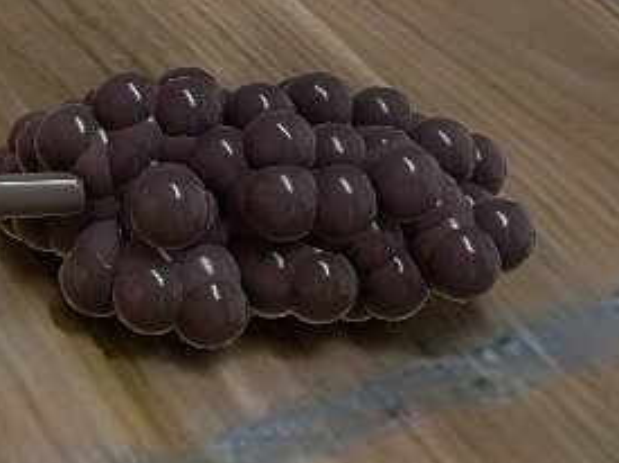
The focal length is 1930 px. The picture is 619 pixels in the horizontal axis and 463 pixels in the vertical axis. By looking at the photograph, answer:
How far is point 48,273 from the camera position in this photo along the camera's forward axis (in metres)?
0.511

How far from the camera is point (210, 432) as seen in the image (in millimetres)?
469

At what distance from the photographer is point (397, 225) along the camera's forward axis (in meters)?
0.486

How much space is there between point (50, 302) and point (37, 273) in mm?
13

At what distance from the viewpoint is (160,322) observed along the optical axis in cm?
47.7

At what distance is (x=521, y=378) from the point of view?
0.494 m

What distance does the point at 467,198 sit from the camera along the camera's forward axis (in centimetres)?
50.1

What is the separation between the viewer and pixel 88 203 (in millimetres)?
490

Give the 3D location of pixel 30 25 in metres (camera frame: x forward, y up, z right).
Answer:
(0.606, 0.065, -0.088)

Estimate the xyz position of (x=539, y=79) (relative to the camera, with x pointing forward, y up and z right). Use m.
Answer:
(0.608, 0.048, 0.072)

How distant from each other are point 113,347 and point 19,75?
12.7 cm

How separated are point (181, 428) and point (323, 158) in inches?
2.97

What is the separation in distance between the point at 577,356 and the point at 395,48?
150 mm

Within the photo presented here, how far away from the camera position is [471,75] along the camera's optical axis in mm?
606

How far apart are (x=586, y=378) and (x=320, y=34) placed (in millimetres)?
171

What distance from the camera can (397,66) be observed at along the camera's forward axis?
607 mm

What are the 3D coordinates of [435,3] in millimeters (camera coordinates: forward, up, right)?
(639, 76, 42)

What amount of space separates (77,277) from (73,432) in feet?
0.138
